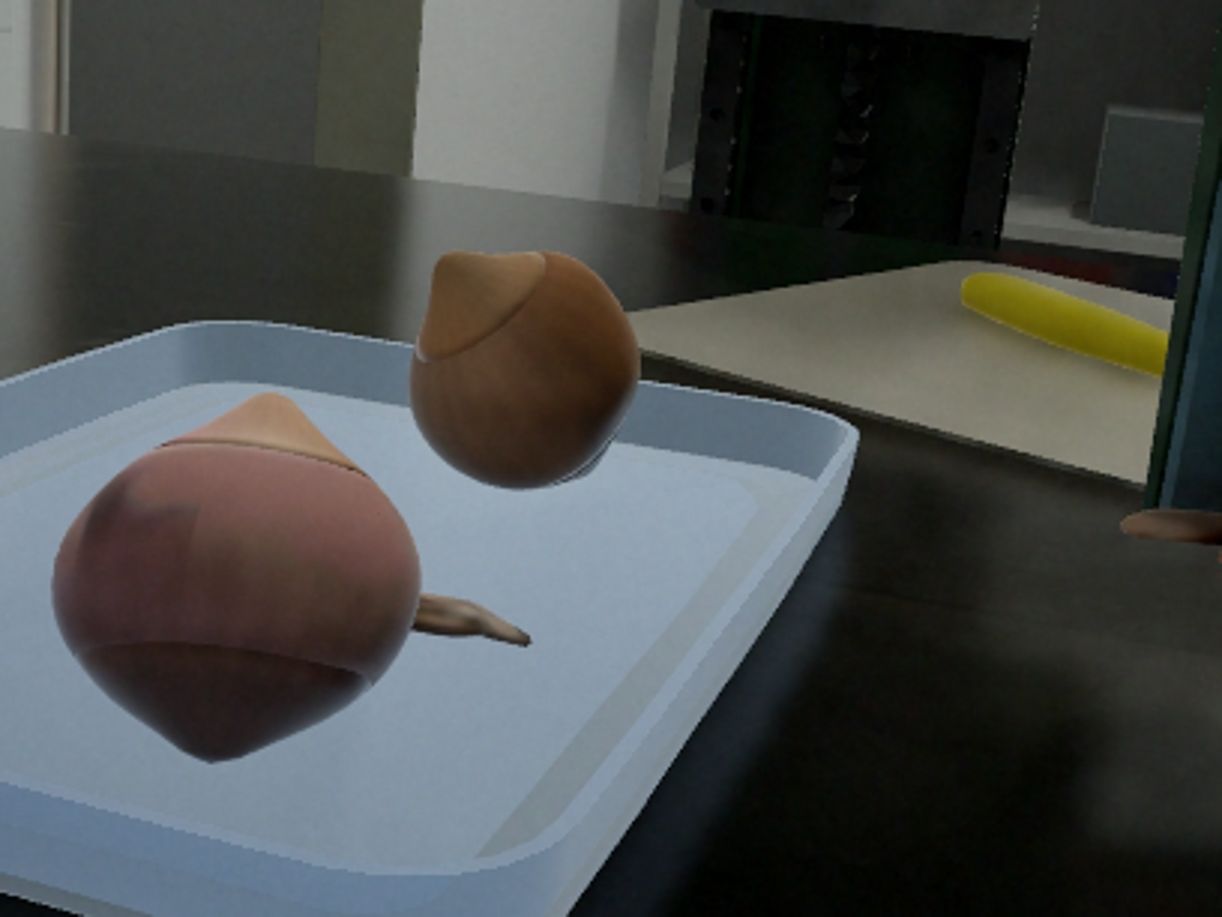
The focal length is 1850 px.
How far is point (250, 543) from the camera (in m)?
0.18
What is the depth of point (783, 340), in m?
0.44
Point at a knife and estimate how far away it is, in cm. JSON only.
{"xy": [1058, 322], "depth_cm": 45.9}
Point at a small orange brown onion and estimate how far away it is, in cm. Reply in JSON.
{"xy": [519, 361], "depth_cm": 27.9}
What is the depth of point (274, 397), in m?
0.20
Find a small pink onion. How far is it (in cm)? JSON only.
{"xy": [238, 570], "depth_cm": 18.0}
